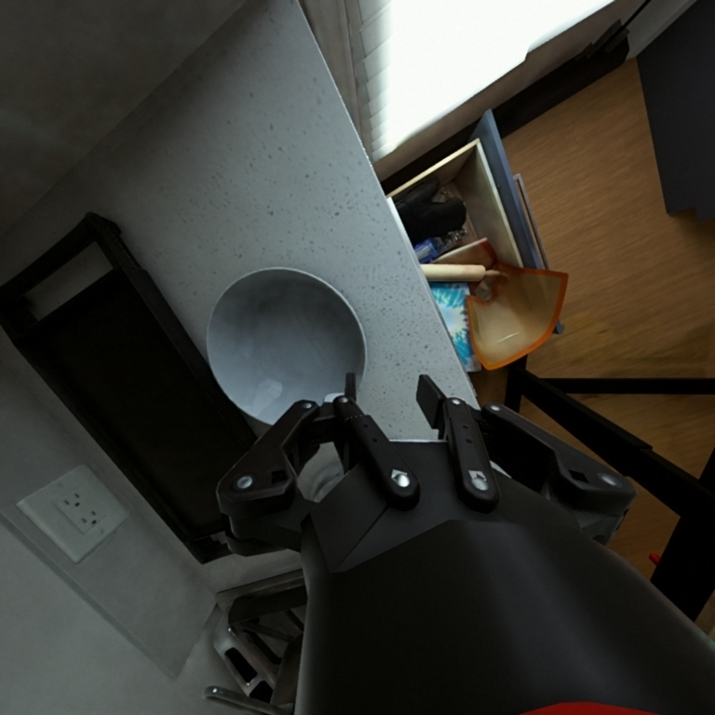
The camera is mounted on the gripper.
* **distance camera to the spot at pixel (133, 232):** 29 cm
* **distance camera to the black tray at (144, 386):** 33 cm
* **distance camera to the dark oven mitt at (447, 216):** 78 cm
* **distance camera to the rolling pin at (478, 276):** 85 cm
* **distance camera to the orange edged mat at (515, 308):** 88 cm
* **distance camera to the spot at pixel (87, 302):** 31 cm
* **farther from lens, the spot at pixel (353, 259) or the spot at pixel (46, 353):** the spot at pixel (46, 353)
